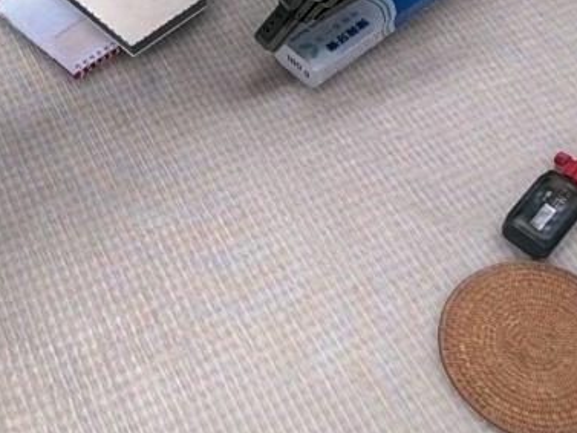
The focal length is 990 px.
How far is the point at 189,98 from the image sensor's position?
927 millimetres

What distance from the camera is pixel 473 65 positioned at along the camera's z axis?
96.8 cm

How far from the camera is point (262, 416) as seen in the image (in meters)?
0.771

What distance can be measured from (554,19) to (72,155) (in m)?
0.503

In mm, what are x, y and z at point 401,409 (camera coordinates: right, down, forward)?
(88, 150, 780)

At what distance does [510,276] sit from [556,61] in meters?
0.259

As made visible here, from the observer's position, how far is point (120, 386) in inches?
30.61

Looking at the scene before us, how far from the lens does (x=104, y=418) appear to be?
76.4cm

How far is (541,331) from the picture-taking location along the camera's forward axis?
81.1 centimetres

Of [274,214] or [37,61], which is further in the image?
[37,61]

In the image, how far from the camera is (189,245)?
2.773ft

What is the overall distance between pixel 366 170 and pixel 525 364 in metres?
0.223

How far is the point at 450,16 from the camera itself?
1.000 metres

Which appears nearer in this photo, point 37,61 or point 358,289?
point 358,289

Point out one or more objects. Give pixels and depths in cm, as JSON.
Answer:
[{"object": "small black bottle", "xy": [550, 208], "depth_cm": 84.4}, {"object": "brown round woven coaster", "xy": [560, 371], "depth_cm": 79.4}]

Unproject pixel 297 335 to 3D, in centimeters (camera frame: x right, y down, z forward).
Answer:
(0.8, 9.6, 80.7)

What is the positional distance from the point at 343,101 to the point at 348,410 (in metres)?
0.303
